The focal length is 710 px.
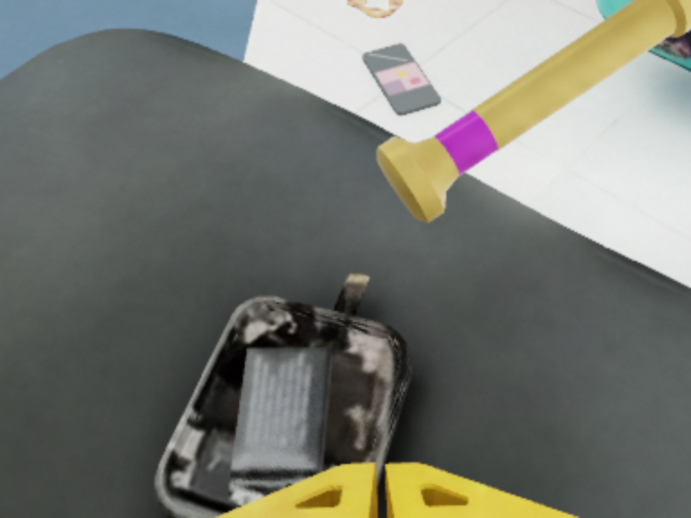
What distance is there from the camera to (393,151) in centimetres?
10.3

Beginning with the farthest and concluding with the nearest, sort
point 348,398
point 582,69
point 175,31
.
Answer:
point 175,31
point 348,398
point 582,69

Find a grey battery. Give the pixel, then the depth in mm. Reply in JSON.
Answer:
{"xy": [272, 421], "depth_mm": 121}

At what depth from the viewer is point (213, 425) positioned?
0.430 feet

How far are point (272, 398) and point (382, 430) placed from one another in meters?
0.020

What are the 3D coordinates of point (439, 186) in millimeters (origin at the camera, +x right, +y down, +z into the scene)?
(14, -11, 104)

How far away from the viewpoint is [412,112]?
1.041 m

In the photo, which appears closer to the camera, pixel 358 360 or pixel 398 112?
pixel 358 360

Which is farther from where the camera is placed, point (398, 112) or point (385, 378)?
point (398, 112)

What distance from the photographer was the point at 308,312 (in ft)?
0.464

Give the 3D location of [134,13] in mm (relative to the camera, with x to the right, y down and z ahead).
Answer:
(-357, -415, 1201)

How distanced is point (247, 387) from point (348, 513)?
0.050 m

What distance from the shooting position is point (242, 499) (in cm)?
11.6

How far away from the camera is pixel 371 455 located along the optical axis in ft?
0.402

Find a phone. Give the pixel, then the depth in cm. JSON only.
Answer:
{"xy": [407, 83], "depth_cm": 107.1}

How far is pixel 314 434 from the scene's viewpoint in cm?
11.9

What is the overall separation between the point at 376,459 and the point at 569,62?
72 mm

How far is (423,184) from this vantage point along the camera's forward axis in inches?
4.00
